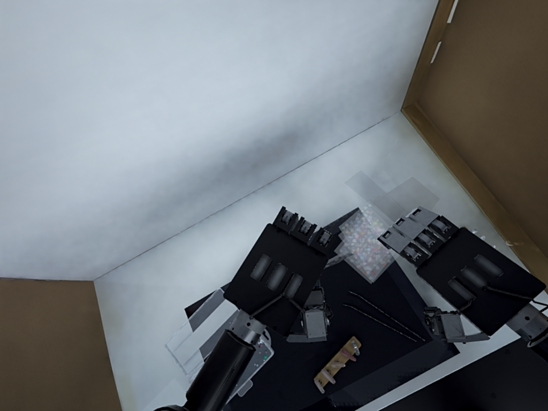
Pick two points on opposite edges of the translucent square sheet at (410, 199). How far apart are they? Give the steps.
Physical span ≈ 7.1 cm
Endpoints: (402, 208), (424, 186)
Apparent span = √((424 - 402)² + (208 - 186)²) = 31 px
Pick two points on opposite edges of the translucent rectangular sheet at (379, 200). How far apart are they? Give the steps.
Physical span ≈ 13.3 cm
Endpoints: (352, 176), (397, 216)
Apparent span = √((397 - 352)² + (216 - 176)²) = 60 px
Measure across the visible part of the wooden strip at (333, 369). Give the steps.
Physical span ≈ 11.5 cm
Endpoints: (317, 387), (359, 342)
Apparent span = √((359 - 317)² + (387 - 342)²) = 62 px
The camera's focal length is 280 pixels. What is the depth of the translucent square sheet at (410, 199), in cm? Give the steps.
Depth = focal length · physical span / apparent span = 280 · 7.1 / 31 = 64.1 cm
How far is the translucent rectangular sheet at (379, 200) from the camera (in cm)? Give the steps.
Depth = focal length · physical span / apparent span = 280 · 13.3 / 60 = 62.1 cm
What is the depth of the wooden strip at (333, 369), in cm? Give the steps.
Depth = focal length · physical span / apparent span = 280 · 11.5 / 62 = 51.9 cm
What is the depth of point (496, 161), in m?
0.529
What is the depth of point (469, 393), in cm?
78.5
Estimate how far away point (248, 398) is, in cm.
56.5
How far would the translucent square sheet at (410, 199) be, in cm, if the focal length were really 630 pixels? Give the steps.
Depth = focal length · physical span / apparent span = 630 · 7.1 / 31 = 144.3 cm
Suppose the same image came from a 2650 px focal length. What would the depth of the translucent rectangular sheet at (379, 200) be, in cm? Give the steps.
Depth = focal length · physical span / apparent span = 2650 · 13.3 / 60 = 587.4 cm
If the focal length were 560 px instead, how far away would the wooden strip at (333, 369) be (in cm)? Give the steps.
Depth = focal length · physical span / apparent span = 560 · 11.5 / 62 = 103.9 cm
